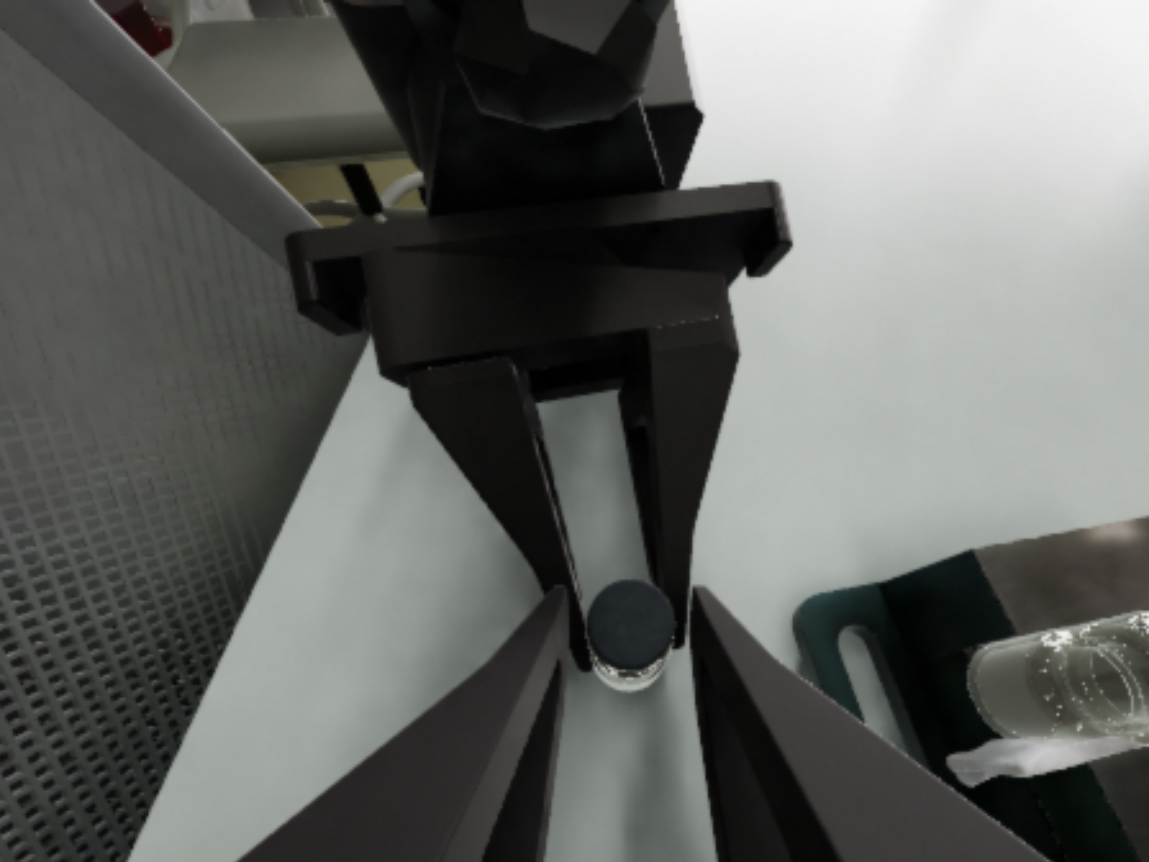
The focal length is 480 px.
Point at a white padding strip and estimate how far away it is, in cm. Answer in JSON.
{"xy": [1024, 755], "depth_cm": 8.7}
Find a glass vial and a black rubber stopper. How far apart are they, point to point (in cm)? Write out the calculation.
Glass vial: pixel (1129, 676), depth ≈ 9.1 cm
Black rubber stopper: pixel (634, 634), depth ≈ 10.0 cm
Difference in the image plane ≈ 9.5 cm
Depth difference = 10.0 - 9.1 = 0.9 cm
Straight-line distance = sqrt(difference in the image plane^2 + depth difference^2) = sqrt(9.5^2 + 0.9^2) = 9.5 cm
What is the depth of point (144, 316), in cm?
13.9
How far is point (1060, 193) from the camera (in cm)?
26.2
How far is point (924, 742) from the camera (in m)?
0.120
